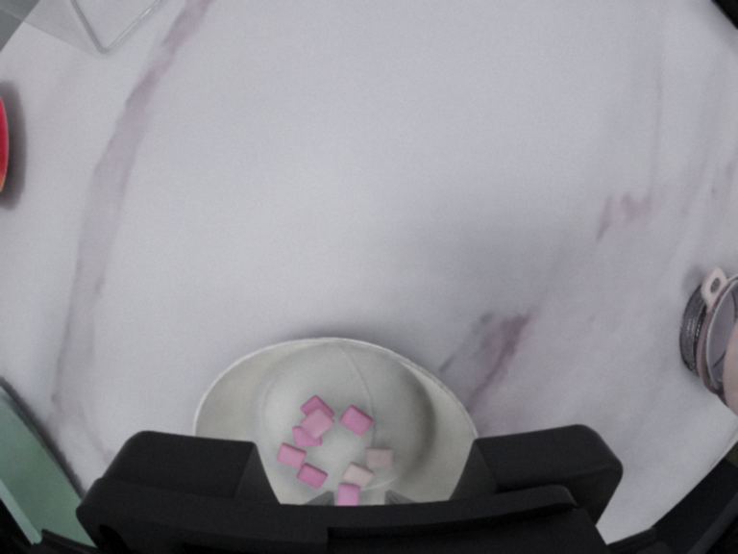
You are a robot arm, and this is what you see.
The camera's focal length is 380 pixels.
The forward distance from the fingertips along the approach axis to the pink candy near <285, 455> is 0.041 metres.
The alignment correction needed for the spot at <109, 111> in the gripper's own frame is 0.148 metres left and 0.171 metres up.
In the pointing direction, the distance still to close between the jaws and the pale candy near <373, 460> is 0.038 metres.
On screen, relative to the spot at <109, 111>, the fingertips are lower.
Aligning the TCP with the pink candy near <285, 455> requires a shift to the left.
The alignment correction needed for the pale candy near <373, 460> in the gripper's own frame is 0.008 metres right and 0.014 metres down.
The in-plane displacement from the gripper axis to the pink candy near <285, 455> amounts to 0.038 metres left and 0.014 metres down.
